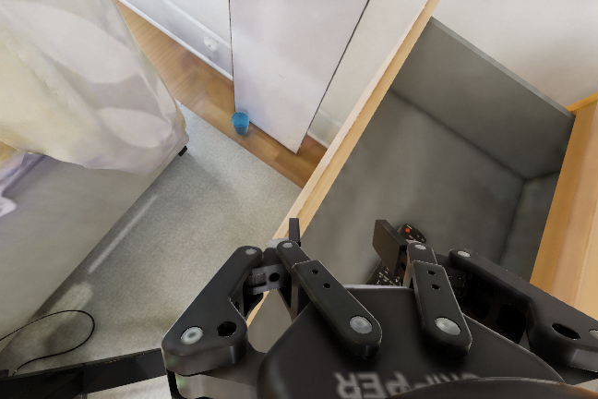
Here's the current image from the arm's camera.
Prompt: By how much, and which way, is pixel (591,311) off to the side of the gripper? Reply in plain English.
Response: The sideways correction needed to align the end effector with pixel (591,311) is 261 mm to the right.

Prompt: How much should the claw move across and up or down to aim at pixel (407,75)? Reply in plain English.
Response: The in-plane displacement between the gripper axis and pixel (407,75) amounts to 199 mm to the right and 167 mm up.

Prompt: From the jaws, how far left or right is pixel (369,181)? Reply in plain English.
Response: The lateral move that lines the hand up with pixel (369,181) is 121 mm to the right.

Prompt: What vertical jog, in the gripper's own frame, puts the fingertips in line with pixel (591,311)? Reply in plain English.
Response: The gripper-frame vertical offset from the gripper line to pixel (591,311) comes out to 100 mm down.

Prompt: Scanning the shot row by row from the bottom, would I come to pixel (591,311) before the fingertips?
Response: Yes.

